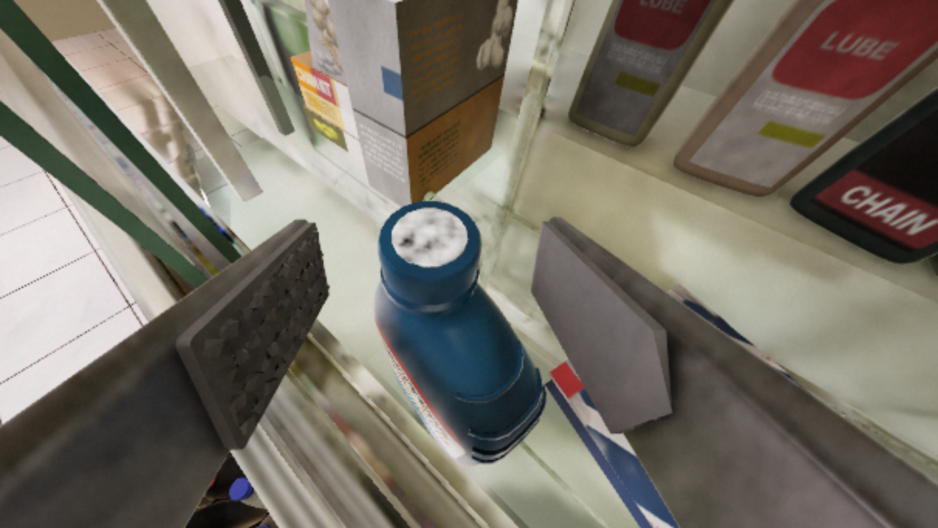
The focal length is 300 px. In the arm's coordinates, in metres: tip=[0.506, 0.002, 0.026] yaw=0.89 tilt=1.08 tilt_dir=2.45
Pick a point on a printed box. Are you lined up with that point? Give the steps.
Printed box: pixel (431, 37)
Spot straight below the gripper: (431, 275)
Offset right in the picture ≈ 0.003 m
Offset up in the picture ≈ 0.268 m
Picture right, in the arm's axes = (cos(yaw), sin(yaw)) = (cos(0.89), sin(0.89)) = (0.629, 0.777)
Picture up, in the arm's axes = (-sin(yaw), cos(yaw)) = (-0.777, 0.629)
Move = offset right × picture right + offset up × picture up = 0.003 × (0.629, 0.777) + 0.268 × (-0.777, 0.629) = (-0.206, 0.171) m
Goal = tip + move = (0.506, 0.002) + (-0.206, 0.171) = (0.300, 0.173) m
Distance to move = √((-0.206)² + 0.171²) = 0.268 m
Lined up (within 0.02 m)? 0.268 ≥ 0.02, so no
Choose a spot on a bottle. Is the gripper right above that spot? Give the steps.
Bottle: pixel (828, 68)
Spot straight below the gripper: (431, 275)
Offset right in the picture ≈ 0.346 m
Offset up in the picture ≈ 0.217 m
Picture right, in the arm's axes = (cos(yaw), sin(yaw)) = (cos(0.89), sin(0.89)) = (0.629, 0.777)
Picture up, in the arm's axes = (-sin(yaw), cos(yaw)) = (-0.777, 0.629)
Move = offset right × picture right + offset up × picture up = 0.346 × (0.629, 0.777) + 0.217 × (-0.777, 0.629) = (0.049, 0.405) m
Goal = tip + move = (0.506, 0.002) + (0.049, 0.405) = (0.555, 0.407) m
Distance to move = √(0.049² + 0.405²) = 0.408 m
Lined up (within 0.02 m)? 0.408 ≥ 0.02, so no
